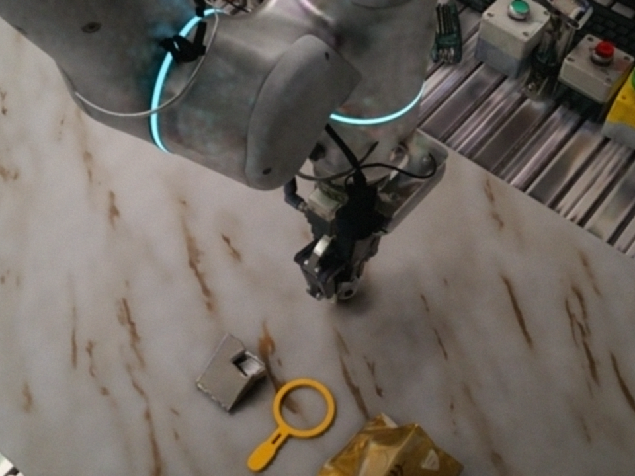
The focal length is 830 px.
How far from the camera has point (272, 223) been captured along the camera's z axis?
96.8cm

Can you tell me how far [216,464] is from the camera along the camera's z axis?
2.655 ft

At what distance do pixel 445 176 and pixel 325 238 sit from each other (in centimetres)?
28.3

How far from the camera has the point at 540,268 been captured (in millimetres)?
940

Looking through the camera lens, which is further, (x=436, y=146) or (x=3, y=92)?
(x=3, y=92)

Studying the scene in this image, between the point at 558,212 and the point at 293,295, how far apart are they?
33.8cm

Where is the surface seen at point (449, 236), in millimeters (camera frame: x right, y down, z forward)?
(154, -2, 963)

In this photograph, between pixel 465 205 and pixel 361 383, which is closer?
pixel 361 383

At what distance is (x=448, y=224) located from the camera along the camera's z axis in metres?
0.972

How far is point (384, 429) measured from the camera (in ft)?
2.586

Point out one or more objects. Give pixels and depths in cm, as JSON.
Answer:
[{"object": "small grey bracket", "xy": [221, 365], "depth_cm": 84.6}, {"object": "yellow bubble ring", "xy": [258, 455], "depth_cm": 81.0}]

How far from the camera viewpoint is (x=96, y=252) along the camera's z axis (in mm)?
942

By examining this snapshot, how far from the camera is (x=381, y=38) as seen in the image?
543 millimetres

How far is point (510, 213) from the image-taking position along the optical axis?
983mm

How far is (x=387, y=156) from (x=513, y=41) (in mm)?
494

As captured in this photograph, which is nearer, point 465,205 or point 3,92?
point 465,205

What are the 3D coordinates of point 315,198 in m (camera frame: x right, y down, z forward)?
(-0.002, -0.034, 0.723)

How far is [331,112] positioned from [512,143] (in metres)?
0.535
